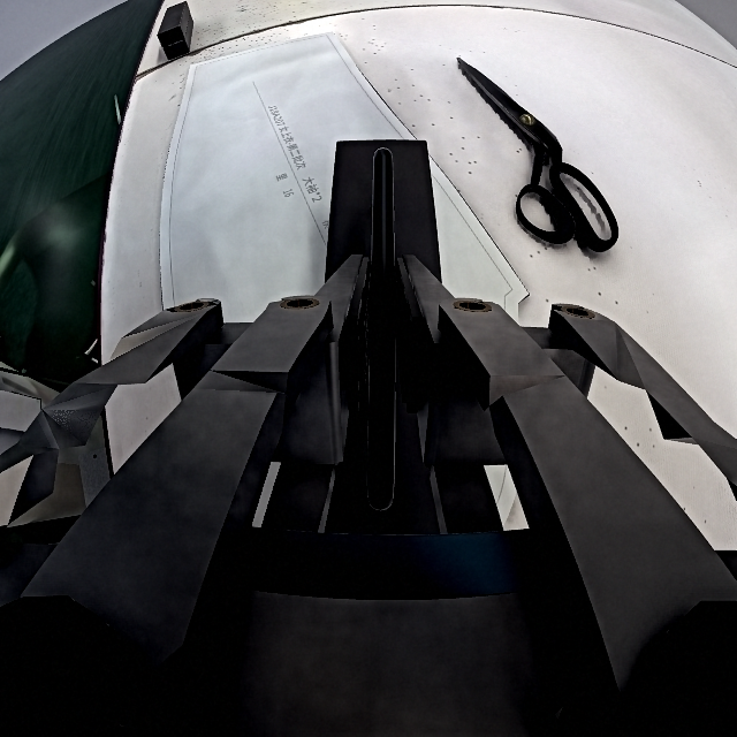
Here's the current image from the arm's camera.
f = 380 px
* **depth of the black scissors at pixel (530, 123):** 28.4 centimeters
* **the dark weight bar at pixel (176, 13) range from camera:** 35.0 centimeters
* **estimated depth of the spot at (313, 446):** 6.2 centimeters
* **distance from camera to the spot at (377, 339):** 11.3 centimeters
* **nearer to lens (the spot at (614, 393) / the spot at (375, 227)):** The spot at (375, 227)
